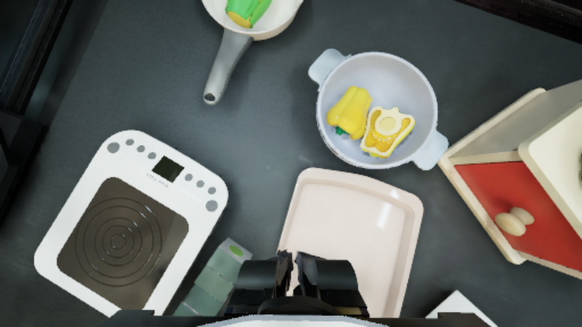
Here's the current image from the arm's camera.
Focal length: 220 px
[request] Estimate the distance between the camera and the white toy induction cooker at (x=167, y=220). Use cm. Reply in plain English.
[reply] The distance from the camera to the white toy induction cooker at (x=167, y=220) is 23.4cm.
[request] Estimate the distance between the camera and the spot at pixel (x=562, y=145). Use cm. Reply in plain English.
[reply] Judging by eye, the spot at pixel (x=562, y=145) is 15.9cm from the camera.
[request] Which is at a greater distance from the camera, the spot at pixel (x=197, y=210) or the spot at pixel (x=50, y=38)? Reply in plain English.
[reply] Between the spot at pixel (x=50, y=38) and the spot at pixel (x=197, y=210), the one that lies farther from the camera is the spot at pixel (x=50, y=38).
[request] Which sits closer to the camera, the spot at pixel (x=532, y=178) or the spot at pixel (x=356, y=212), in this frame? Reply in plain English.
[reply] From the camera's viewpoint, the closer of the spot at pixel (x=532, y=178) and the spot at pixel (x=356, y=212) is the spot at pixel (x=532, y=178).
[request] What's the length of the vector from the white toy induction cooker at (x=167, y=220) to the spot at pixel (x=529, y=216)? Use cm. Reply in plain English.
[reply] The actual distance between the white toy induction cooker at (x=167, y=220) and the spot at pixel (x=529, y=216) is close to 34.9cm.
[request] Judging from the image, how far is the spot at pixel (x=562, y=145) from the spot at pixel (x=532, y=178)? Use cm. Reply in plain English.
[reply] The estimated distance from the spot at pixel (x=532, y=178) to the spot at pixel (x=562, y=145) is 3.2cm.
